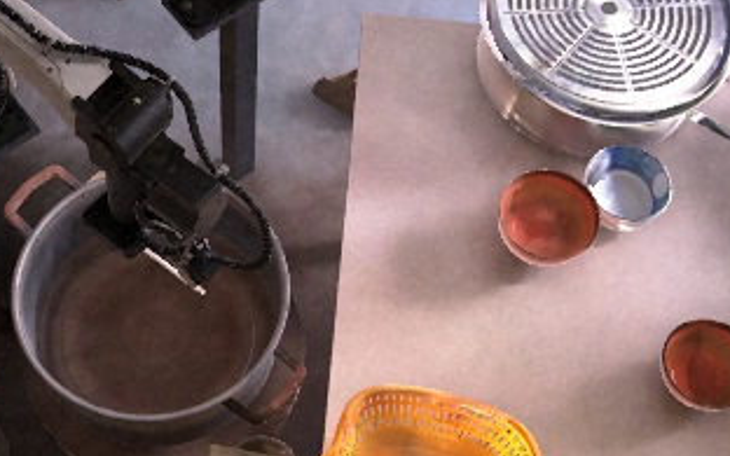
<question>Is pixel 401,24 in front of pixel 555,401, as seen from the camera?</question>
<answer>No.</answer>
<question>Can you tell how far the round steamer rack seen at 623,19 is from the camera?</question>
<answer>Approximately 5.1 feet.</answer>
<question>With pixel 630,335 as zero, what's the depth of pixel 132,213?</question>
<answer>Approximately -0.9 feet.</answer>
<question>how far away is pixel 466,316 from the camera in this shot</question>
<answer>Approximately 4.8 feet.</answer>
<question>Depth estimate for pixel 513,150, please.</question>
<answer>Approximately 5.2 feet.</answer>
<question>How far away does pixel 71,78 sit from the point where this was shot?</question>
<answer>Approximately 3.5 feet.</answer>
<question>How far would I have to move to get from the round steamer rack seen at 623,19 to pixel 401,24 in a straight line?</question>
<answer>Approximately 1.0 feet.</answer>
